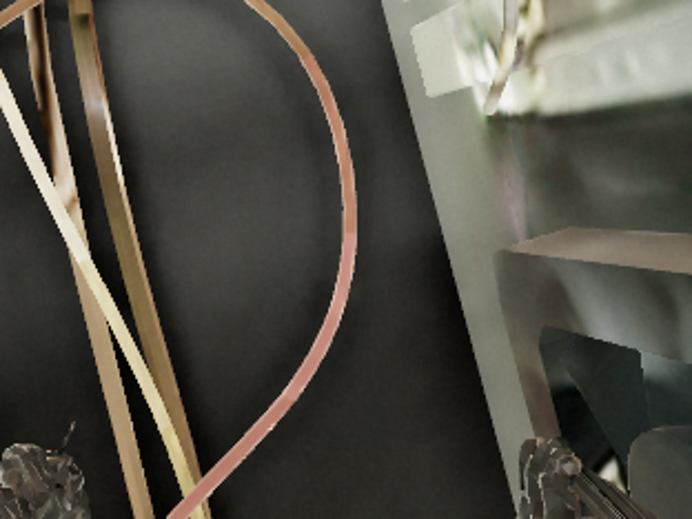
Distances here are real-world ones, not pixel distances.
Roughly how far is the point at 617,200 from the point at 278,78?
0.093 m

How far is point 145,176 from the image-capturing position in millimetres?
216

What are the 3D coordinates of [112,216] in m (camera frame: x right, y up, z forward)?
(-0.049, 0.009, 0.204)

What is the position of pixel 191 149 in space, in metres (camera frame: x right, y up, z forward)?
(-0.034, 0.024, 0.219)

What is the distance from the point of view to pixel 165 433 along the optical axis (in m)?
0.207

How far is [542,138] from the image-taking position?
0.566ft

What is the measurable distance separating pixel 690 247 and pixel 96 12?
0.449 ft

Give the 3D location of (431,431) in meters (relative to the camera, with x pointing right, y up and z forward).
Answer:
(0.020, -0.041, 0.237)

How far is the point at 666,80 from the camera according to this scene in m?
0.134

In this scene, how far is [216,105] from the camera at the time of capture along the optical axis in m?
0.219

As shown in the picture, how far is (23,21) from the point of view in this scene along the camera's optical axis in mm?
208

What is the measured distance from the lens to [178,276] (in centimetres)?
21.9

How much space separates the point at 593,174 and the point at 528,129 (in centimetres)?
2.0

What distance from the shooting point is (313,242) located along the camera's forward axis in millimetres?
227

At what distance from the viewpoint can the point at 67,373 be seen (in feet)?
0.703

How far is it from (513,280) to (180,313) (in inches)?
3.31

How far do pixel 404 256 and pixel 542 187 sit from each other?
6.0cm

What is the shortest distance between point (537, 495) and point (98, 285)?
13.7cm
